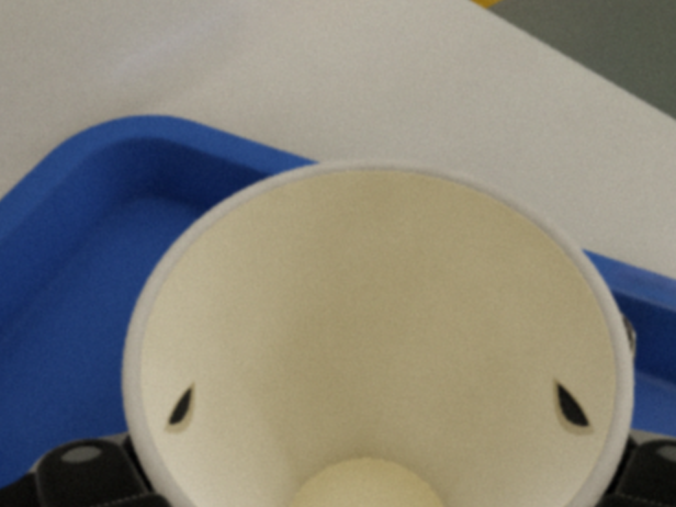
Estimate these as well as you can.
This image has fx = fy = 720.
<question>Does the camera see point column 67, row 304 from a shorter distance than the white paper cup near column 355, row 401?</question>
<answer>No.</answer>
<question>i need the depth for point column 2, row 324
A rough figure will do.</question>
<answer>31 cm.</answer>
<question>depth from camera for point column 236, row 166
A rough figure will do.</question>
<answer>33 cm.</answer>
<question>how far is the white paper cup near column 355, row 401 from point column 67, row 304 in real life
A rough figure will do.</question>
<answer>18 cm.</answer>
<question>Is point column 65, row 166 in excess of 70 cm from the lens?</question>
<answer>No.</answer>
